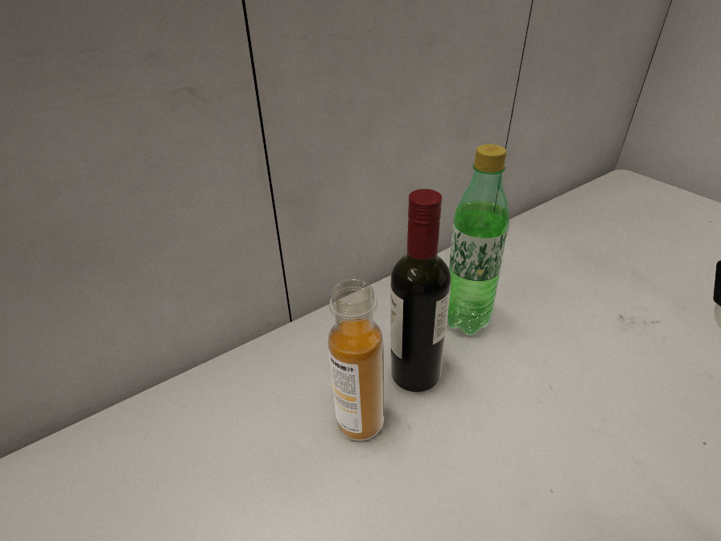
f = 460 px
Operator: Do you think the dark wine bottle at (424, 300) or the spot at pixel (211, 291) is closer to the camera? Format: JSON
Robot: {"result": "dark wine bottle at (424, 300)"}
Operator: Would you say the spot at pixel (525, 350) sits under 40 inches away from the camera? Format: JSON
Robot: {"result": true}
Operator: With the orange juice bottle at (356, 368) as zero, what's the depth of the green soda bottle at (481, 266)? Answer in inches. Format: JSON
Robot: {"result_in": 4.3}
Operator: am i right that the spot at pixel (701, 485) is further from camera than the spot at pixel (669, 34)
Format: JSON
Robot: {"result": false}
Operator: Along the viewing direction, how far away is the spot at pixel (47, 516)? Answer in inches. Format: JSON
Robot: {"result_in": 16.9}
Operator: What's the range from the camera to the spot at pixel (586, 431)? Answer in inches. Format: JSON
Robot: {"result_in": 18.6}
